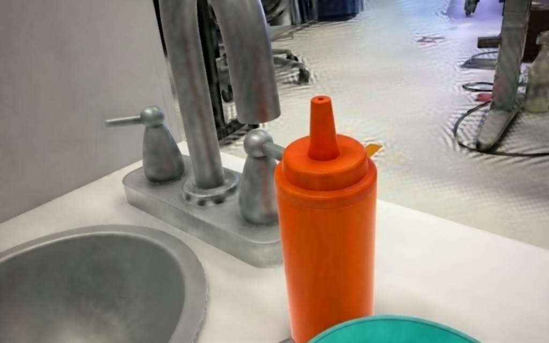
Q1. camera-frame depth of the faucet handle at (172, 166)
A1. 11.8 inches

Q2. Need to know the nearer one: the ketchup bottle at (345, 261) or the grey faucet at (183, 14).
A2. The ketchup bottle

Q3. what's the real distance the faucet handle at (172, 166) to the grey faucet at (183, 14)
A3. 4.5 inches

